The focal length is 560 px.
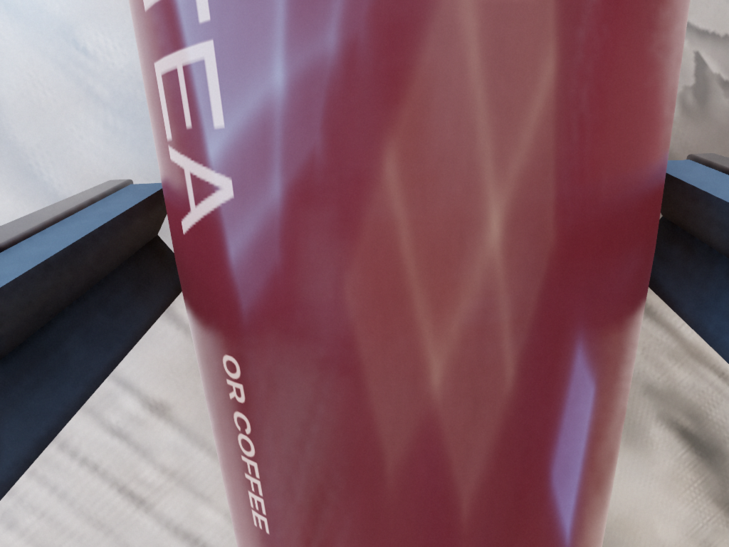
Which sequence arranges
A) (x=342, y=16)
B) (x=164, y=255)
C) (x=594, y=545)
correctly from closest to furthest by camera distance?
(x=342, y=16), (x=594, y=545), (x=164, y=255)

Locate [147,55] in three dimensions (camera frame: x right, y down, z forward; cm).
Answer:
(-2.7, -2.7, 6.9)

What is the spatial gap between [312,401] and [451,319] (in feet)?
0.061

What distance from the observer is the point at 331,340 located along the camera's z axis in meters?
0.060

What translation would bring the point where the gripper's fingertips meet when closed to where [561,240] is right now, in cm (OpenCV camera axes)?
(1.3, 1.1, -5.6)

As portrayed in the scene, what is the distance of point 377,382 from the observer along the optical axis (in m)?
0.060

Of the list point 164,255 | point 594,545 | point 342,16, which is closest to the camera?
point 342,16

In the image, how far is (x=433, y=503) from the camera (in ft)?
0.210

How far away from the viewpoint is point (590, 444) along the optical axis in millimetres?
69

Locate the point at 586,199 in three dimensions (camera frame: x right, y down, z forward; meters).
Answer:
(0.023, -0.008, 0.059)

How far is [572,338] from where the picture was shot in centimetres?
6.3

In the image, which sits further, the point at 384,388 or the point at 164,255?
the point at 164,255

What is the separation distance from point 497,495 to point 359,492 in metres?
0.016

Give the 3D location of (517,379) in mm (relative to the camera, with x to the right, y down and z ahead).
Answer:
(17, 12, 61)

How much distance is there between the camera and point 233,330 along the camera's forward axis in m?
0.067

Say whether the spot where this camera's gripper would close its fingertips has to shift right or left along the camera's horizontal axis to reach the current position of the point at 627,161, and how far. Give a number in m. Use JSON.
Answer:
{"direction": "right", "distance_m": 0.021}

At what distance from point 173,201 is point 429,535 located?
52 mm

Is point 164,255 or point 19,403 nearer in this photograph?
point 19,403

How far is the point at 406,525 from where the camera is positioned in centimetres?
6.5

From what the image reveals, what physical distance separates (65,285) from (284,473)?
36 mm

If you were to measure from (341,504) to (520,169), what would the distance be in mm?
43

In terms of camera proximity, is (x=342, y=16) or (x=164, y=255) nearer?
(x=342, y=16)

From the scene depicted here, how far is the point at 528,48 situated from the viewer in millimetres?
53

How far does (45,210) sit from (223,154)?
0.123 ft

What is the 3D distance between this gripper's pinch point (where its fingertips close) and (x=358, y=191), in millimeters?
60

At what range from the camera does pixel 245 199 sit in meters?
0.061
